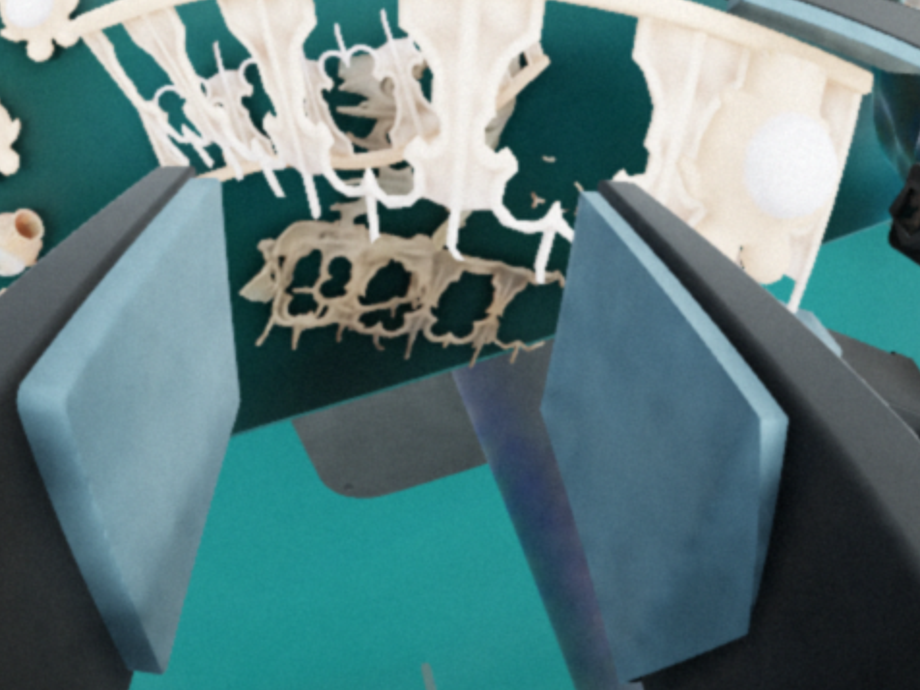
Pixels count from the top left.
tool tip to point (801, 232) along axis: 45 millimeters
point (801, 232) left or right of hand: Right
